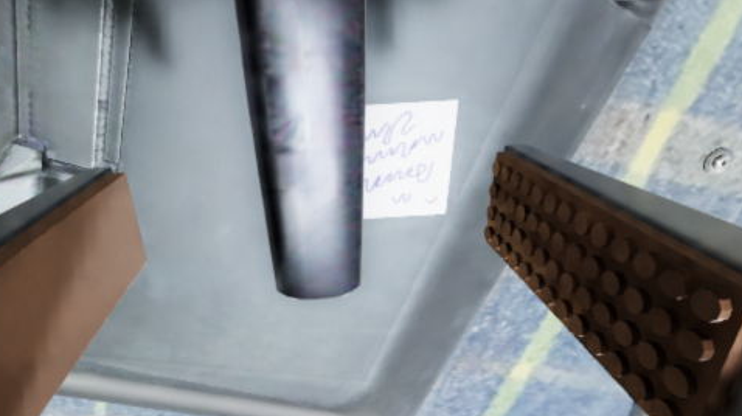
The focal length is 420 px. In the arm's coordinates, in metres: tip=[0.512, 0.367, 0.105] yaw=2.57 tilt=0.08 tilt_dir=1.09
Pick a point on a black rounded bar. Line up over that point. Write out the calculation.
Black rounded bar: pixel (287, 62)
Where the gripper would land: (306, 121)
Offset right in the image ≈ -0.004 m
Offset up in the image ≈ 0.020 m
Image right, in the arm's axes = (cos(yaw), sin(yaw)) = (cos(2.57), sin(2.57)) = (-0.841, 0.541)
Image up, in the arm's axes = (-sin(yaw), cos(yaw)) = (-0.541, -0.841)
Move = offset right · image right + offset up · image up = -0.004 · (-0.841, 0.541) + 0.020 · (-0.541, -0.841) = (-0.007, -0.019) m
Goal = tip + move = (0.512, 0.367) + (-0.007, -0.019) = (0.505, 0.348) m
Length of the move = √((-0.007)² + (-0.019)²) = 0.02025 m
Lined up before the move (within 0.02 m)? 0.02025 ≥ 0.02, so no
